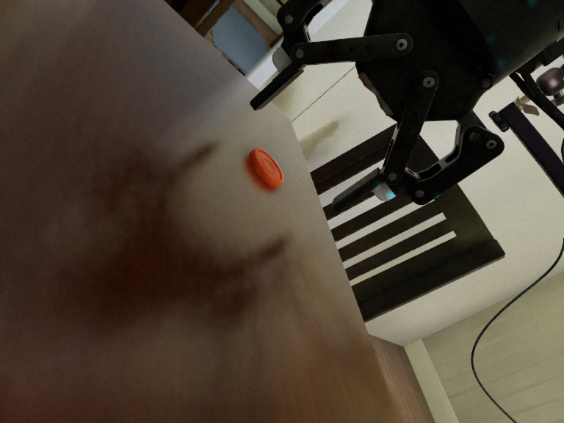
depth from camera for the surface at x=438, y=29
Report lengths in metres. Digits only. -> 0.209
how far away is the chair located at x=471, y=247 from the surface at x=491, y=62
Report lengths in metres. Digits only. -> 0.561
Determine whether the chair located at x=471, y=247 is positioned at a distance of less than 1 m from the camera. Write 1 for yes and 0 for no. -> 1
